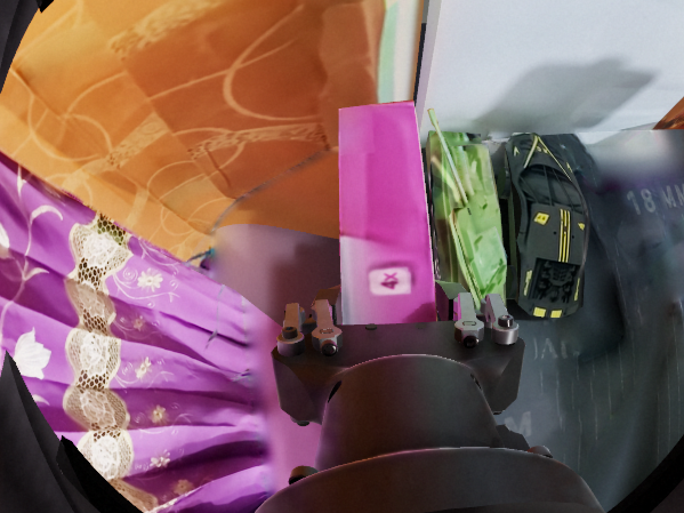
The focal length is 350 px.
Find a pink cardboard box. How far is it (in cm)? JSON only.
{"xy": [378, 168], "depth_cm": 22.0}
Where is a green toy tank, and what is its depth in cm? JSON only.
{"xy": [453, 189], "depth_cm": 30.9}
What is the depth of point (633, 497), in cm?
0.9
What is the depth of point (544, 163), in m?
0.349
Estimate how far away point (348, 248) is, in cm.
20.7
